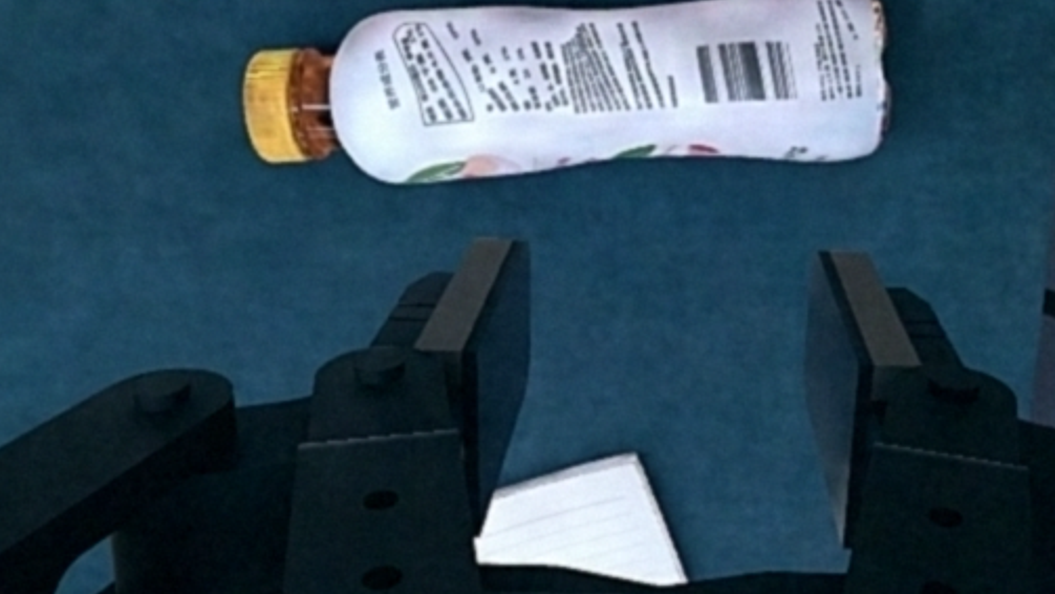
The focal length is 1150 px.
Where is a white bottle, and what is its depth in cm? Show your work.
Pixel: (774, 91)
Endpoints: (289, 98), (880, 68)
Size in the image = √((880 − 289)² + (98 − 68)²) = 592 px
Actual size ≈ 20.0 cm
Depth = focal length × actual size / size in the image = 1150 × 20.0 / 592 = 38.9 cm
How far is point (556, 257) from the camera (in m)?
0.459
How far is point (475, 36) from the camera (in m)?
0.382
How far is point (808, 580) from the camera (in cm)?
8.6
